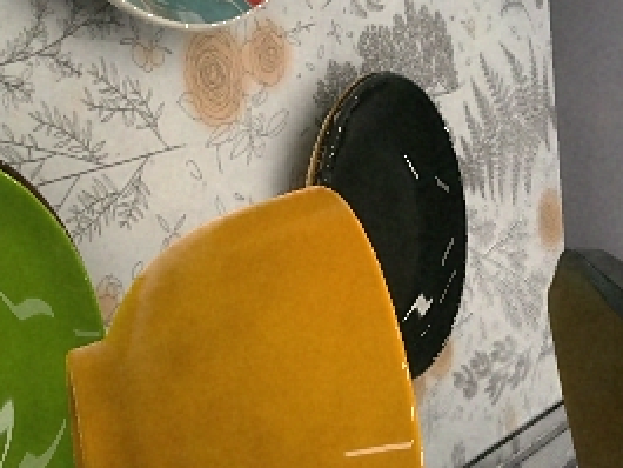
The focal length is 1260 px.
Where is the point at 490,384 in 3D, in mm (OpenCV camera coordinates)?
(108, 91, 759)

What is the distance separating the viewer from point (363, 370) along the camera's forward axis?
229mm

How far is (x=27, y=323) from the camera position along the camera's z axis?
426mm

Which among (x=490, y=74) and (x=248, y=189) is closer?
(x=248, y=189)

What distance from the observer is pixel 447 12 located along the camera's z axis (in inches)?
28.33

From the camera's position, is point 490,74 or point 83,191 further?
point 490,74

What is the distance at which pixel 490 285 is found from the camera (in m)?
0.761

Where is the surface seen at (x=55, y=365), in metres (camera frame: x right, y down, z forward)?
(-0.089, 0.046, 0.433)

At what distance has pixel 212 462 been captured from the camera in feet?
0.750

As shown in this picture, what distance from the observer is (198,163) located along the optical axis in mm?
527

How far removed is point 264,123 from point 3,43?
0.513ft

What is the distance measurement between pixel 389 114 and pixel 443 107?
8.9cm

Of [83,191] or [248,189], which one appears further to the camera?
[248,189]

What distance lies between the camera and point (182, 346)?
0.238 metres

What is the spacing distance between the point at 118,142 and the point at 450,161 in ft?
0.780

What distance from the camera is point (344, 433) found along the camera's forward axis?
226 mm

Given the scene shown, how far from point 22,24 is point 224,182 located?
12.7cm
